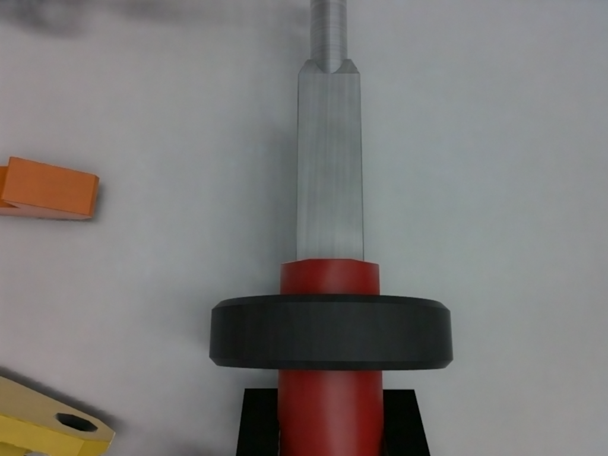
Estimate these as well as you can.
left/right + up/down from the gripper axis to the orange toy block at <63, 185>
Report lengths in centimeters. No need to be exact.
7 cm left; 3 cm up

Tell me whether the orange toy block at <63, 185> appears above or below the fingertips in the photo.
above

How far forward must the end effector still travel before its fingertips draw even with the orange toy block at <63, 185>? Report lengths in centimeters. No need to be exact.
5 cm

